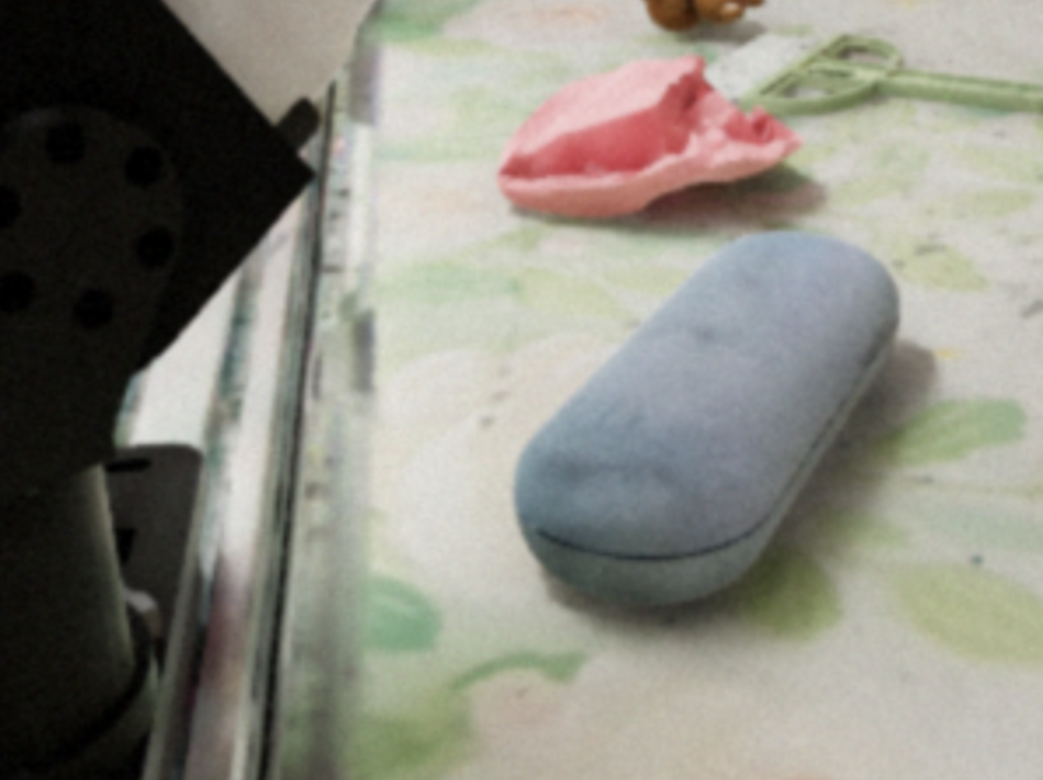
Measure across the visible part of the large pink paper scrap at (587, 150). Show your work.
Actual size ≈ 9.3 cm
Opposite edges: (497, 179), (734, 105)
Size in pixels = √((734 − 497)² + (179 − 105)²) = 248 px
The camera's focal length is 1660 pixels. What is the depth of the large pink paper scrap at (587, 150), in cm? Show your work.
Distance = focal length × actual size ÷ size in pixels = 1660 × 9.3 ÷ 248 = 62.3 cm
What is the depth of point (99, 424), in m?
0.261
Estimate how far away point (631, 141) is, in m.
0.602
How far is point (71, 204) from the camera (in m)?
0.248
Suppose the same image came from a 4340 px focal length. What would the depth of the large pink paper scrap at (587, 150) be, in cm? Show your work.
Distance = focal length × actual size ÷ size in pixels = 4340 × 9.3 ÷ 248 = 162.8 cm
